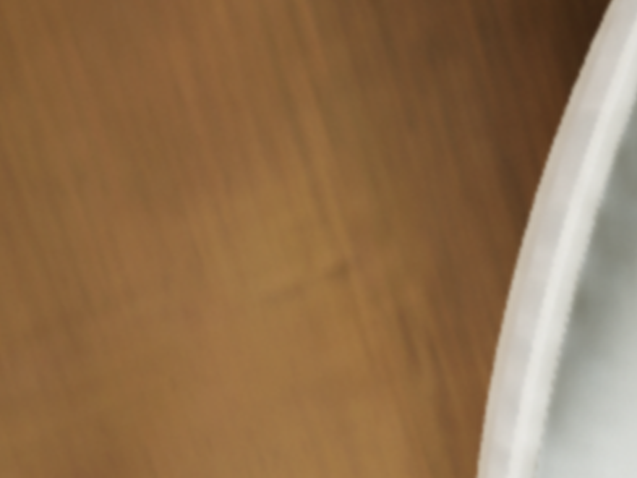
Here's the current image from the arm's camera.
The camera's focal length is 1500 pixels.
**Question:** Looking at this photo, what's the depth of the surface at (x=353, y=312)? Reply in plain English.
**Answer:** The distance from the camera to the surface at (x=353, y=312) comes out to 0.147 m.

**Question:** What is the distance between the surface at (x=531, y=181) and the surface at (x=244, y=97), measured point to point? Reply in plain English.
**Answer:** distance from the surface at (x=531, y=181) to the surface at (x=244, y=97) is roughly 0.031 m

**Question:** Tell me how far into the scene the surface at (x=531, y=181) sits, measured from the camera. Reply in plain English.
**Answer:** In camera coordinates, the surface at (x=531, y=181) has a depth of 0.151 m.

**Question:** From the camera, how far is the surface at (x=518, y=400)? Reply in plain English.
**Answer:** The surface at (x=518, y=400) sits 0.077 m from the camera.

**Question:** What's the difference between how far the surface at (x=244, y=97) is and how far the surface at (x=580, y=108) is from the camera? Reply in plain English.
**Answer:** Taking the surface at (x=580, y=108) as the reference, the surface at (x=244, y=97) is farther away by 0.062 m.

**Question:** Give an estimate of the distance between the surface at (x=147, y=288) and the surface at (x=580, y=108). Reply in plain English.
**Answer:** In the real scene, the surface at (x=147, y=288) and the surface at (x=580, y=108) are separated by 0.069 m, point to point.

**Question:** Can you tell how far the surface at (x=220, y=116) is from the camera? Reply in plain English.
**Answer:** By my estimate, the surface at (x=220, y=116) is 0.141 m from the camera.

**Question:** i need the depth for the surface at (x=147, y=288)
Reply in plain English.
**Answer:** The estimated depth of the surface at (x=147, y=288) from the camera is 0.141 m.

